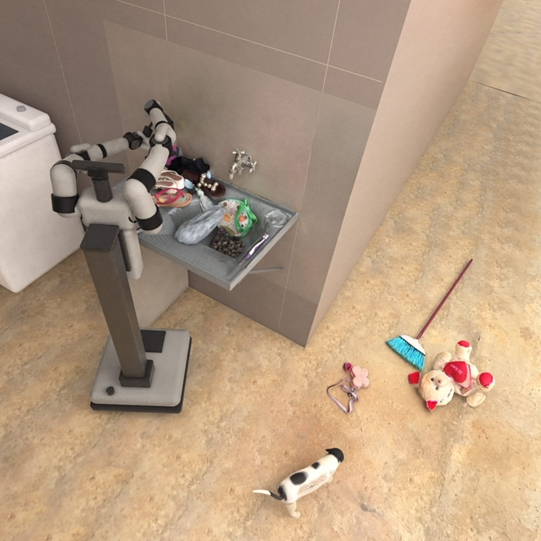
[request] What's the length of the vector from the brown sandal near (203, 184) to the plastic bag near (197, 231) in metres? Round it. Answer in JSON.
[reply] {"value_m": 0.3}
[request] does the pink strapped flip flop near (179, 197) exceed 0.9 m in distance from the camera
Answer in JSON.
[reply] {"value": true}
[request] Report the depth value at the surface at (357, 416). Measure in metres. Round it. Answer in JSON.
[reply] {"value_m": 2.5}
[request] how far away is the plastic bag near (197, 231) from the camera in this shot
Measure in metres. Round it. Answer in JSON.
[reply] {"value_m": 1.9}
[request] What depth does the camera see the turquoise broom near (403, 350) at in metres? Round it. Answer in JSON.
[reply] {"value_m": 2.8}
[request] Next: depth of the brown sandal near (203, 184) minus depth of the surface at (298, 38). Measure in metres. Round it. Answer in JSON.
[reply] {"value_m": 0.6}
